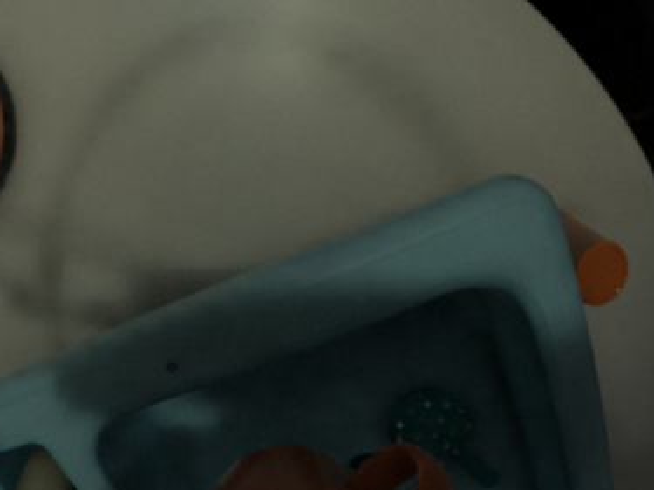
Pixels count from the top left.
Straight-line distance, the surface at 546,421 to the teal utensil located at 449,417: 5 cm.
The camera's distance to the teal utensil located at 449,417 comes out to 23 cm.
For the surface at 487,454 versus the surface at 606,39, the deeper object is the surface at 606,39.
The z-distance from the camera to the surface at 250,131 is 24 cm.
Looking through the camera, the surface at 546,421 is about 18 cm away.
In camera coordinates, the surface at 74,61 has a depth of 22 cm.
